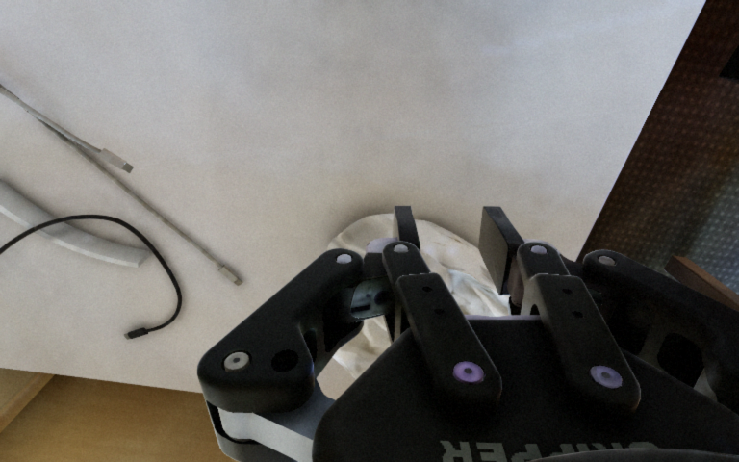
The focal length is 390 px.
sideways move needed to align with the short cable at (114, 160)?

26.4 cm to the left

Distance of the cable at (224, 269) from the gripper fingertips?

29.5 cm

Sideways, where's the black cable at (8, 244) compared to the fingertips?

36.5 cm to the left

how much sideways and how much vertical for the gripper to target the spot at (117, 2)

22.8 cm to the left, 10.0 cm up

How far forward until the jaws are level with the black cable at (8, 244)?

15.0 cm

